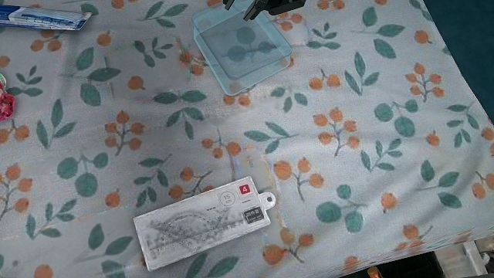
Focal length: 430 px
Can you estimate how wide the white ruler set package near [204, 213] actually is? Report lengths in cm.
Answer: 7.7
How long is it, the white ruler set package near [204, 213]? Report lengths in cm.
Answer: 19.7
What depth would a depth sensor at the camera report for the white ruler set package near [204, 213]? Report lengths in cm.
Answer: 60.8
